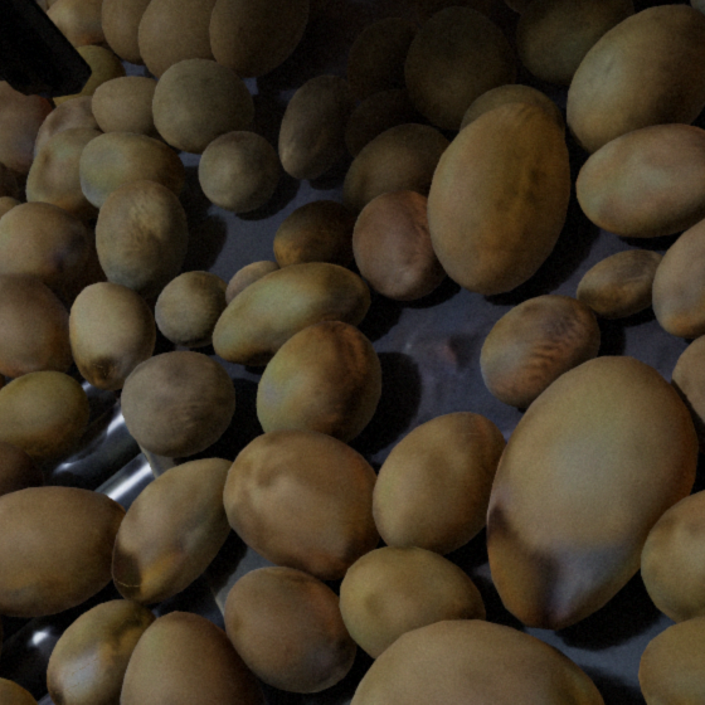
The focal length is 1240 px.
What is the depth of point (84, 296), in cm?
44.0
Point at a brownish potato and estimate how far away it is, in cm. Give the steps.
Pixel: (56, 564)
Edges: (22, 616), (53, 486)
Apparent size = sqrt((53 - 22)^2 + (616 - 486)^2) = 134 px
True size: about 3.9 cm
Distance = focal length * true size / apparent size = 1240 * 3.9 / 134 = 36.1 cm
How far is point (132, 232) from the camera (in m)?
0.443
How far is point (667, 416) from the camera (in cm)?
27.7
